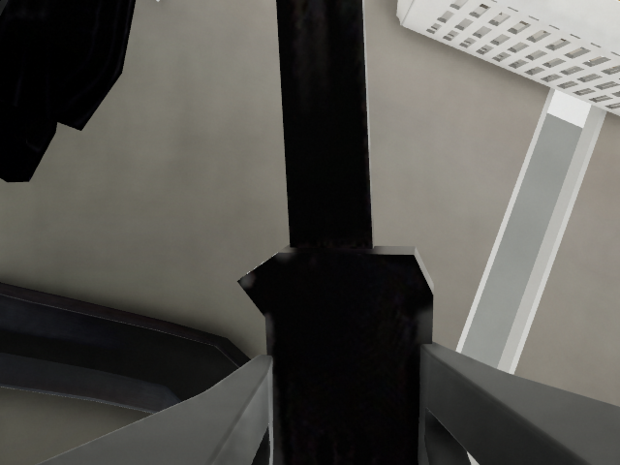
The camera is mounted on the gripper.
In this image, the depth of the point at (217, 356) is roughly 31 cm.
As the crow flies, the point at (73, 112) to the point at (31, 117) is 4 cm.
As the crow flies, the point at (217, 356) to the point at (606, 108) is 22 cm.
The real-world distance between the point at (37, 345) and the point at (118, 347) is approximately 3 cm.
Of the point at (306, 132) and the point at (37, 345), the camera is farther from the point at (37, 345).
